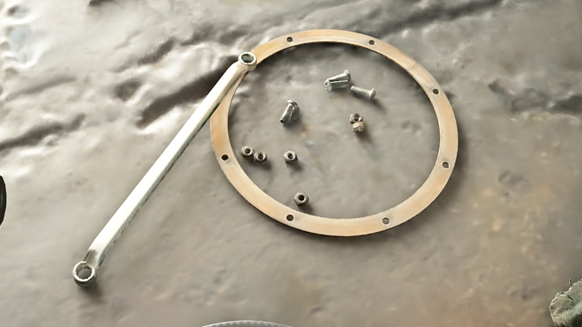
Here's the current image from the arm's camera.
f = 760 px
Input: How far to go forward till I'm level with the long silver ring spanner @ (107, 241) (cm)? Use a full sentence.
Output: The gripper's remaining advance to be level with the long silver ring spanner @ (107, 241) is 20.7 cm.
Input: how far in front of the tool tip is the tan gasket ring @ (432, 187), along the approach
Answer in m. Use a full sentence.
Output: The remaining forward travel before the fingers are even with the tan gasket ring @ (432, 187) is 0.249 m.
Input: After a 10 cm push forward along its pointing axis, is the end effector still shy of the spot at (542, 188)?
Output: Yep
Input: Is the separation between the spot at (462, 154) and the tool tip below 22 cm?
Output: Nope
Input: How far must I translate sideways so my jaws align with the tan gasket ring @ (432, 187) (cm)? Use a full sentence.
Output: The lateral offset of the tan gasket ring @ (432, 187) from the gripper fingertips is 8.2 cm to the right.
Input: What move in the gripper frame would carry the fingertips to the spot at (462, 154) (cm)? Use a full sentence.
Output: The fingertips will meet the spot at (462, 154) after a gripper-frame move of 10.3 cm to the right, 10.9 cm down and 27.3 cm forward.
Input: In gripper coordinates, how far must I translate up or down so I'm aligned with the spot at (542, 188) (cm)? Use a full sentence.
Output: The up/down offset of the spot at (542, 188) from the tool axis, in the end effector's frame, is 12.2 cm down.
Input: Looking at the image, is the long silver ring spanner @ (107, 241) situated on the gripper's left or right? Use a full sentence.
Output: To reach the long silver ring spanner @ (107, 241), the hand has to go left.
